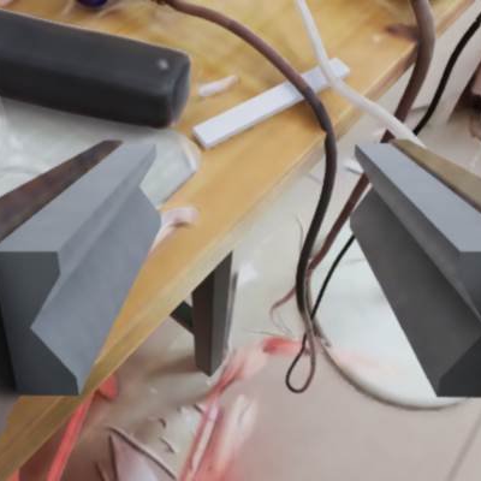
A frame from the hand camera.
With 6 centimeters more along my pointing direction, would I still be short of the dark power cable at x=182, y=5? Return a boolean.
True
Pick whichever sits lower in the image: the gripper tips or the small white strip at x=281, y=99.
The gripper tips
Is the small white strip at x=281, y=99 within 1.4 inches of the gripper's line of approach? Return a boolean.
True
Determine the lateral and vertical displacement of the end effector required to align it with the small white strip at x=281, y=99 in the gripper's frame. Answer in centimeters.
1.0 centimeters right and 1.1 centimeters up
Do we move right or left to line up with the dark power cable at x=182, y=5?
Left
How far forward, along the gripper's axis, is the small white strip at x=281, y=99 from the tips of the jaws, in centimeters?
7.3 centimeters
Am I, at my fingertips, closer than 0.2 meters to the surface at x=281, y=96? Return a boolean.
True
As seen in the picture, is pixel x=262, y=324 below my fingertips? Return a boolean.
True
